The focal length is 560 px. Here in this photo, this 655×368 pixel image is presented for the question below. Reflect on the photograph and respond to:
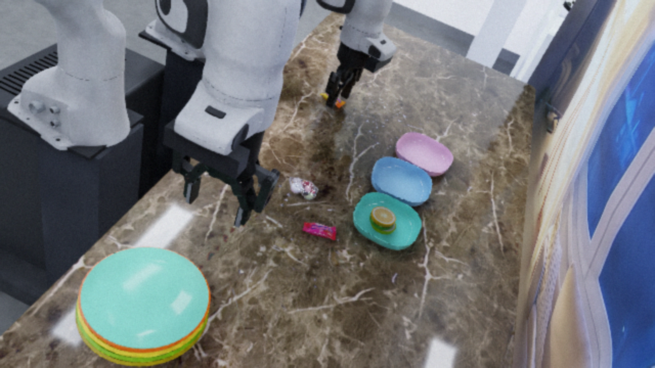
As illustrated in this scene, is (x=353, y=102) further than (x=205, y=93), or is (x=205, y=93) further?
(x=353, y=102)

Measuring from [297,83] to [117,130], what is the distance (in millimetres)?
509

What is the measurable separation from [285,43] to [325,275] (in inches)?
20.30

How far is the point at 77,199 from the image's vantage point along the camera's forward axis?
113.0 centimetres

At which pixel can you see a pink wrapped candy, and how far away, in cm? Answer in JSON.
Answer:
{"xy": [310, 228], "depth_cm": 103.9}

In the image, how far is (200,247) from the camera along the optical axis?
94.8 cm

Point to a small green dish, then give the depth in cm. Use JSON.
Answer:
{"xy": [412, 228], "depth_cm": 112.8}

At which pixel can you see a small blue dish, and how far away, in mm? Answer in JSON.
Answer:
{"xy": [419, 188], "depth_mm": 1235}

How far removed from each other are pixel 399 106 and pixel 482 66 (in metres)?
0.492

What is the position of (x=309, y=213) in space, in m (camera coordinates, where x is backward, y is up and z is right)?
(-1.085, -0.057, -0.035)

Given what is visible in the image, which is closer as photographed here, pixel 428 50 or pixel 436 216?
pixel 436 216

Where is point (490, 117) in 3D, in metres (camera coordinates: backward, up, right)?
(-1.580, 0.189, 0.461)

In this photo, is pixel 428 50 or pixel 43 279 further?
pixel 428 50

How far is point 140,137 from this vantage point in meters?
1.159

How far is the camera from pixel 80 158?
1057 millimetres

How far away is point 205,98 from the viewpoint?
595 millimetres

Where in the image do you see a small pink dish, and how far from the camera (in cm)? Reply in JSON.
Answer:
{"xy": [429, 151], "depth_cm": 135.6}

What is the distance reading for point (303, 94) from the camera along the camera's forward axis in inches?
55.02

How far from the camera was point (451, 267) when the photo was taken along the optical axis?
1082mm

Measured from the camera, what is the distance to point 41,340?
756mm

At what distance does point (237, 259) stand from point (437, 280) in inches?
14.69
